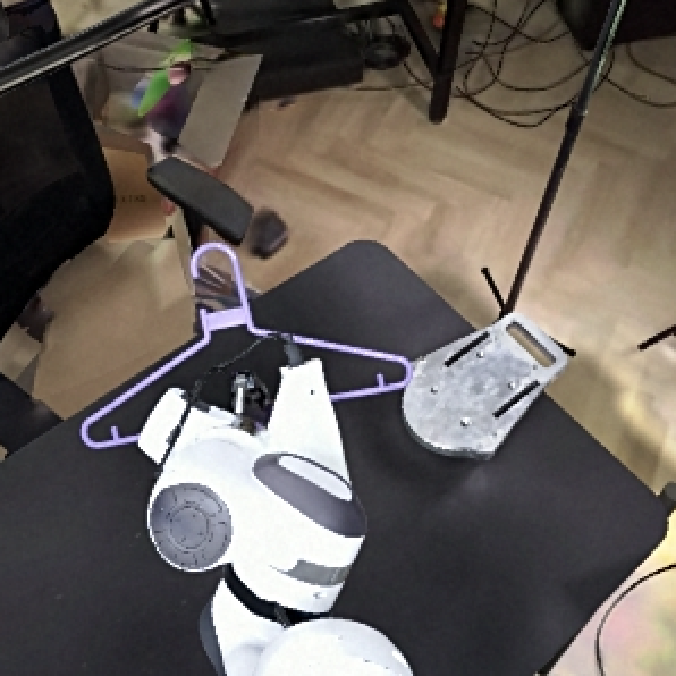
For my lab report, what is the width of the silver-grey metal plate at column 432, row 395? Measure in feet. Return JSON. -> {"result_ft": 0.6}
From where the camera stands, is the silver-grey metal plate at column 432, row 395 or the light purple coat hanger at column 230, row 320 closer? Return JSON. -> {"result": "light purple coat hanger"}
